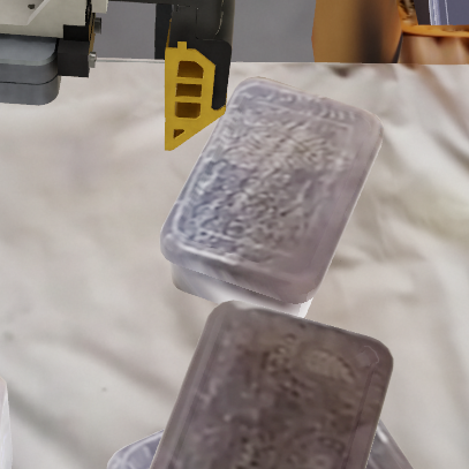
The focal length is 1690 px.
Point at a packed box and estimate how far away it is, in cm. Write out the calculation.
Pixel: (304, 172)
Endpoints: (193, 165), (344, 230)
Span in the image = √((344 − 193)² + (230 − 165)²) = 164 px
Actual span ≈ 9.1 cm
Distance = focal length × actual span ÷ span in the image = 1690 × 9.1 ÷ 164 = 93.8 cm
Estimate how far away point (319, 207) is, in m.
0.923
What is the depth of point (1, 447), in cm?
81.7
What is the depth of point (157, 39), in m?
1.197
